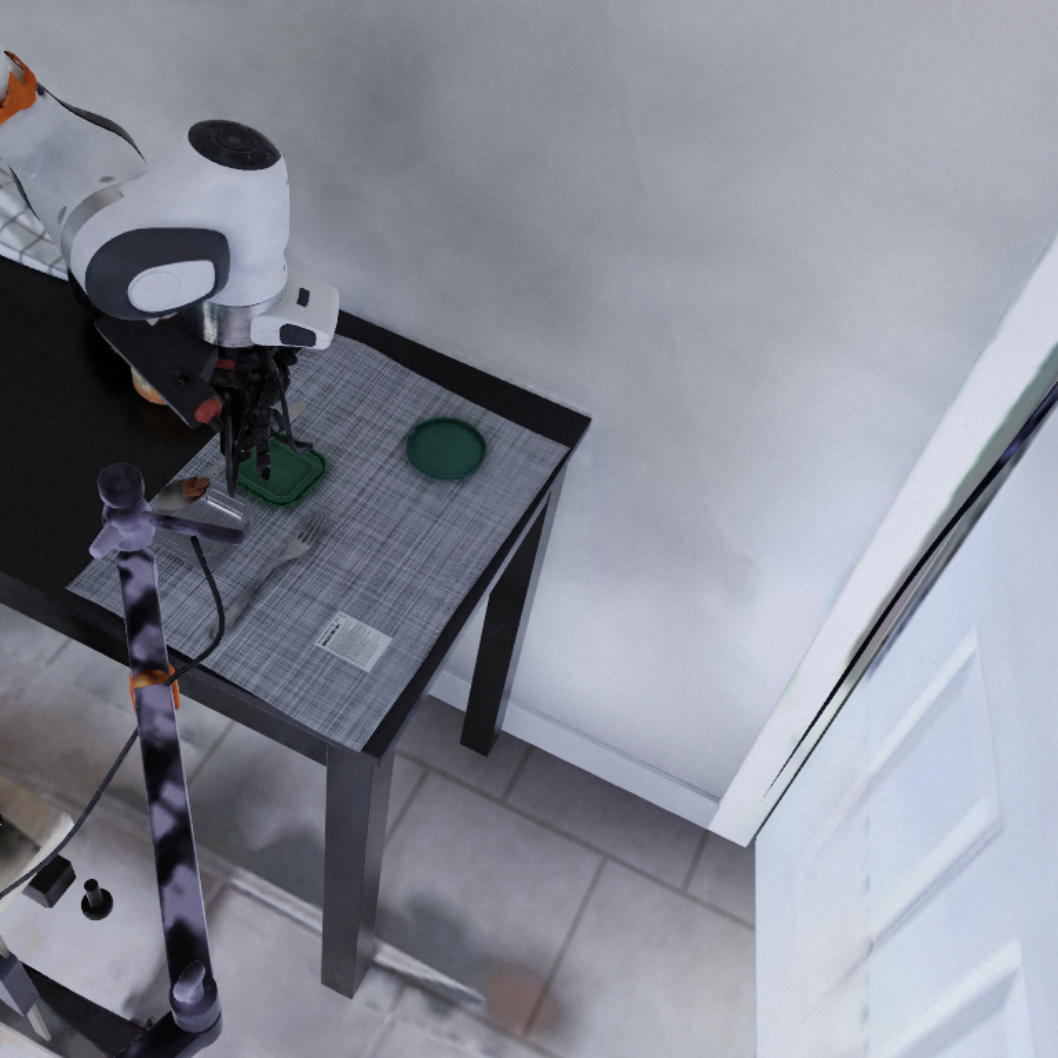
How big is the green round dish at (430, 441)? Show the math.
Actual size ≈ 8.8 cm
Edges: (406, 449), (486, 449)
Size in the image = 486 - 406 = 80 px
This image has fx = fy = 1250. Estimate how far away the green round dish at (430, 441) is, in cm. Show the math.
Depth = focal length * actual size / size in the image = 1250 * 8.8 / 80 = 137.5 cm
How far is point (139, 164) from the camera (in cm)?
97.7
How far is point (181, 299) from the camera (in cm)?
96.6
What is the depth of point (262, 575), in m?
1.223
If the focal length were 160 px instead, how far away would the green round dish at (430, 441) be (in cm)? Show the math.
Depth = focal length * actual size / size in the image = 160 * 8.8 / 80 = 17.6 cm
